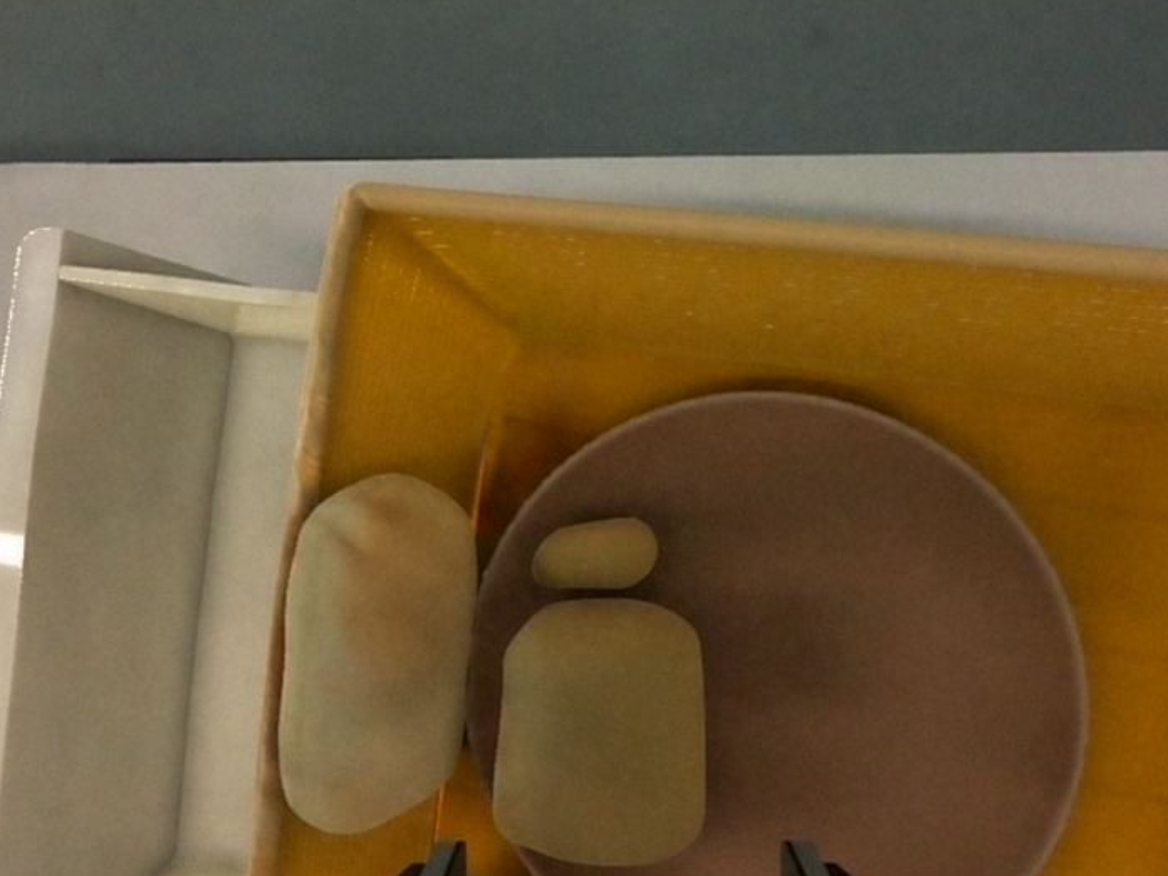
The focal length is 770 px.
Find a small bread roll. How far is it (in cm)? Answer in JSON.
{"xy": [569, 549], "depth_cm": 25.1}
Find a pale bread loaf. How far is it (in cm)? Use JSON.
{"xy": [353, 638], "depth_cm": 22.9}
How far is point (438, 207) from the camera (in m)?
0.227
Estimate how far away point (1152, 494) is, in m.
0.254
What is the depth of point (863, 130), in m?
1.291
